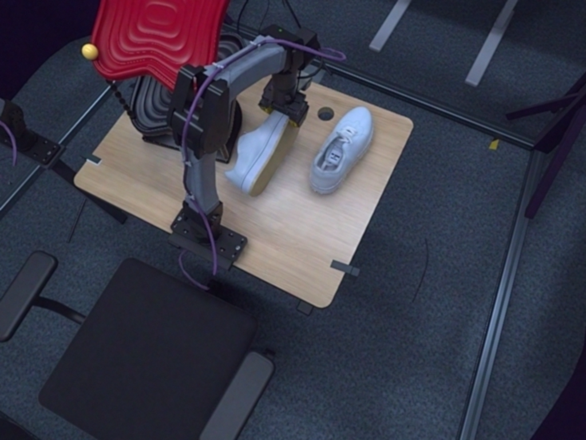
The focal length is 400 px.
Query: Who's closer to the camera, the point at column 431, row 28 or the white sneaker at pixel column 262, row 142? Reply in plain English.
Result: The point at column 431, row 28 and the white sneaker at pixel column 262, row 142 differ in depth, and the closer of them is the white sneaker at pixel column 262, row 142.
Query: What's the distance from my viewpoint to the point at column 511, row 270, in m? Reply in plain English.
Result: From where the picture was taken, the point at column 511, row 270 is about 1.53 m away.
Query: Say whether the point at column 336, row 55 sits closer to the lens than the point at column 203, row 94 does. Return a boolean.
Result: false
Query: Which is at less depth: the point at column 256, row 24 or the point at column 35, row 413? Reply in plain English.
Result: Looking at the point at column 256, row 24 and the point at column 35, row 413, the camera sits closer to the point at column 35, row 413.
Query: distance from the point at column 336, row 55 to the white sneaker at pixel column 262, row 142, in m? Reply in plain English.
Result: distance from the point at column 336, row 55 to the white sneaker at pixel column 262, row 142 is roughly 1.19 m
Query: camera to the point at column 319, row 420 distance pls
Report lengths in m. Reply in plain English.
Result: From the lens, the point at column 319, row 420 is about 1.42 m away.
